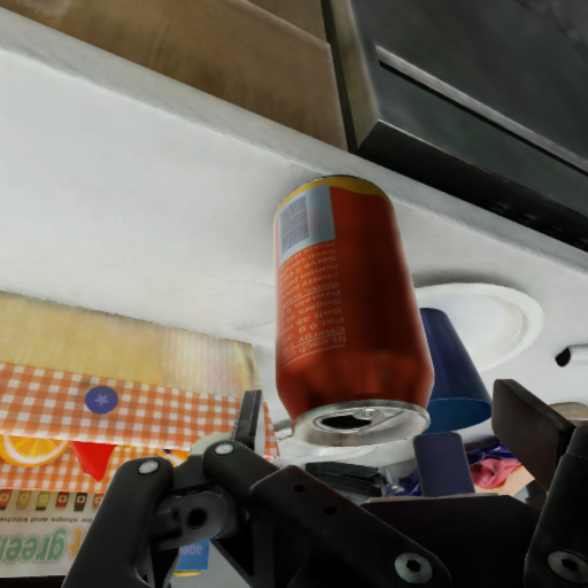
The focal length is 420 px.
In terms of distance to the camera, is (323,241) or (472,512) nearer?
(472,512)

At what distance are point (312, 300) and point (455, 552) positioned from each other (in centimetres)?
10.3

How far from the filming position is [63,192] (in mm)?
216

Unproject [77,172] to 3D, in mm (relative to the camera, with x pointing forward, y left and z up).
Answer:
(206, 107, 60)

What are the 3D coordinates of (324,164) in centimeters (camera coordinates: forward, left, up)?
(21.7, -1.6, 6.7)

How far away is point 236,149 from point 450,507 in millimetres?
169

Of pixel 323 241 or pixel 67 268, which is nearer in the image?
pixel 323 241

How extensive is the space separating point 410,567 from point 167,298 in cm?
26.0

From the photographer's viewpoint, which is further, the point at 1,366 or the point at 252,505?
the point at 1,366

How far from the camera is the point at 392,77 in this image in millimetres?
302

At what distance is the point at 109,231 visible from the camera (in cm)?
24.1

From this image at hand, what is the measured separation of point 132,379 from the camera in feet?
0.931

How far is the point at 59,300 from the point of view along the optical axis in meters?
0.297

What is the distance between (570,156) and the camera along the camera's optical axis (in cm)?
41.8

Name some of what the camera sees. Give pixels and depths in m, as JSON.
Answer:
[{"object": "red soda can", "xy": [335, 246], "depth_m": 0.177}]

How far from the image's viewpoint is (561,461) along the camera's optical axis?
0.306 ft

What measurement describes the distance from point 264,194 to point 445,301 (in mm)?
168

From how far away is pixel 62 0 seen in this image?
211mm
